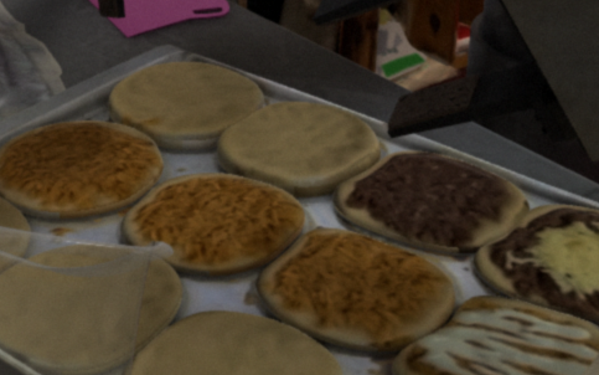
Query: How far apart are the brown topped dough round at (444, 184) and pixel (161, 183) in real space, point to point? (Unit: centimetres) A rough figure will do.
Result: 17 cm.
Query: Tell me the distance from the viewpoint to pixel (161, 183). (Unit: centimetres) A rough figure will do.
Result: 73 cm.
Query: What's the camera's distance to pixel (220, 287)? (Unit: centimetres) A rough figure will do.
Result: 65 cm.
